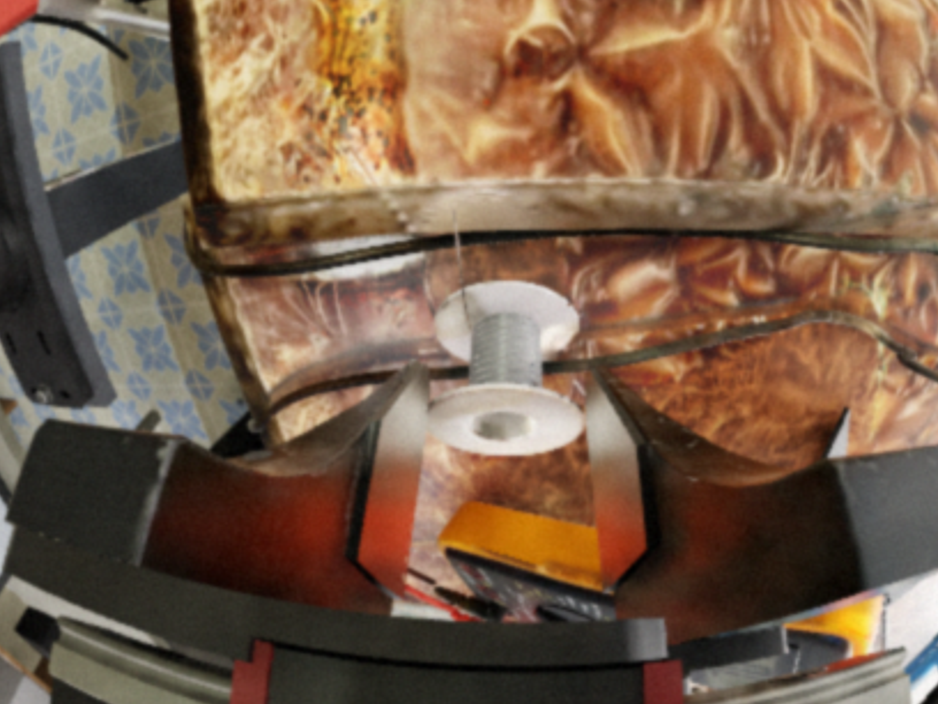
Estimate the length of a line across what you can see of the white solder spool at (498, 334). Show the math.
True size ≈ 4.9 cm
Edge pixels: (434, 328), (574, 342)
Size in pixels = √((574 − 434)² + (342 − 328)²) = 141 px
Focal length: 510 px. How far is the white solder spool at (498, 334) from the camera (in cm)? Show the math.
Depth = focal length × true size / size in pixels = 510 × 4.9 / 141 = 17.7 cm
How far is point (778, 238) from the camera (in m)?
0.151
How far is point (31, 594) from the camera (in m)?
0.769
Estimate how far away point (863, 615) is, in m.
0.112
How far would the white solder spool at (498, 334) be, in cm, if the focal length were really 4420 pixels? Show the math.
Depth = focal length × true size / size in pixels = 4420 × 4.9 / 141 = 153.6 cm
